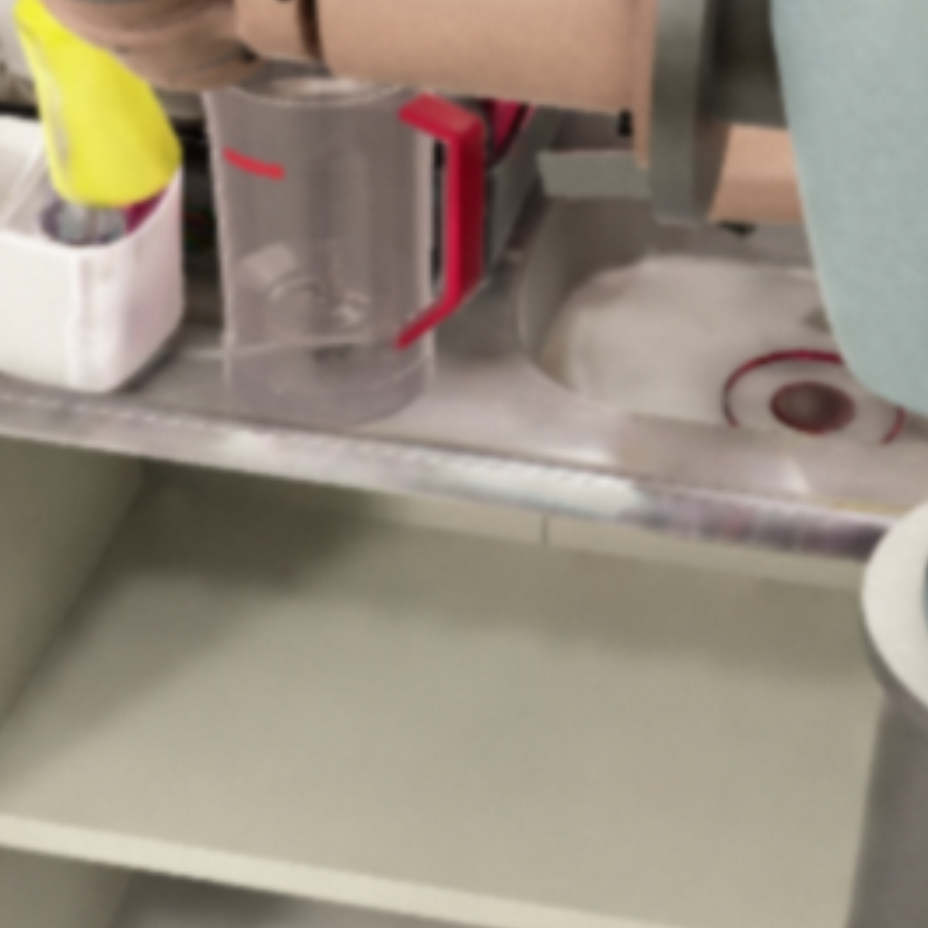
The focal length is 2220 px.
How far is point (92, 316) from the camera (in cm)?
132.3
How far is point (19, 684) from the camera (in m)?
1.84
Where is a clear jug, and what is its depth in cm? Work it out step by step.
Pixel: (281, 138)
Edges: (220, 243), (483, 243)
Apparent size = 483 - 220 = 263 px
Real size ≈ 15.7 cm
Depth = focal length × real size / apparent size = 2220 × 15.7 / 263 = 132.5 cm
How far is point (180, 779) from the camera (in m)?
1.78
